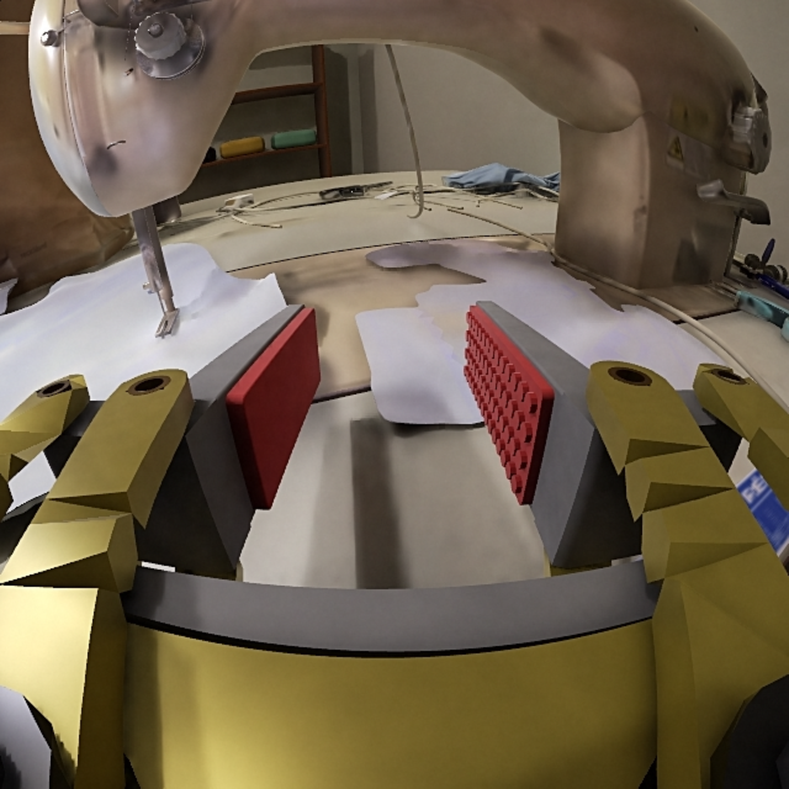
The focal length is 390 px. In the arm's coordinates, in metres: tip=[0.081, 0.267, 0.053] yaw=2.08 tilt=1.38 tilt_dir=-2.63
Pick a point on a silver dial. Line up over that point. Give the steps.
Silver dial: at (753, 141)
Where the gripper would land: (393, 402)
Error right in the picture ~ 0.252 m
Error up in the picture ~ 0.123 m
Picture right, in the arm's axes = (cos(yaw), sin(yaw)) = (cos(2.08), sin(2.08)) = (-0.487, 0.873)
Picture up, in the arm's axes = (-sin(yaw), cos(yaw)) = (-0.873, -0.487)
Move = error right * picture right + error up * picture up = 0.252 * (-0.487, 0.873) + 0.123 * (-0.873, -0.487) = (-0.230, 0.160) m
Goal = tip + move = (0.081, 0.267) + (-0.230, 0.160) = (-0.149, 0.427) m
Distance to move = sqrt((-0.230)**2 + 0.160**2) = 0.280 m
Lined up before moving (within 0.02 m)? 0.280 >= 0.02, so no
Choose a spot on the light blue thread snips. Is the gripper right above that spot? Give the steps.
Light blue thread snips: at (762, 308)
Where the gripper would land: (393, 402)
Error right in the picture ~ 0.266 m
Error up in the picture ~ 0.090 m
Picture right, in the arm's axes = (cos(yaw), sin(yaw)) = (cos(2.08), sin(2.08)) = (-0.487, 0.873)
Picture up, in the arm's axes = (-sin(yaw), cos(yaw)) = (-0.873, -0.487)
Move = error right * picture right + error up * picture up = 0.266 * (-0.487, 0.873) + 0.090 * (-0.873, -0.487) = (-0.208, 0.188) m
Goal = tip + move = (0.081, 0.267) + (-0.208, 0.188) = (-0.127, 0.455) m
Distance to move = sqrt((-0.208)**2 + 0.188**2) = 0.280 m
Lined up (within 0.02 m)? 0.280 >= 0.02, so no
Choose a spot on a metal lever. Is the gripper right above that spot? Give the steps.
Metal lever: at (751, 213)
Where the gripper would land: (393, 402)
Error right in the picture ~ 0.289 m
Error up in the picture ~ 0.144 m
Picture right, in the arm's axes = (cos(yaw), sin(yaw)) = (cos(2.08), sin(2.08)) = (-0.487, 0.873)
Picture up, in the arm's axes = (-sin(yaw), cos(yaw)) = (-0.873, -0.487)
Move = error right * picture right + error up * picture up = 0.289 * (-0.487, 0.873) + 0.144 * (-0.873, -0.487) = (-0.266, 0.182) m
Goal = tip + move = (0.081, 0.267) + (-0.266, 0.182) = (-0.185, 0.449) m
Distance to move = sqrt((-0.266)**2 + 0.182**2) = 0.322 m
Lined up (within 0.02 m)? 0.322 >= 0.02, so no
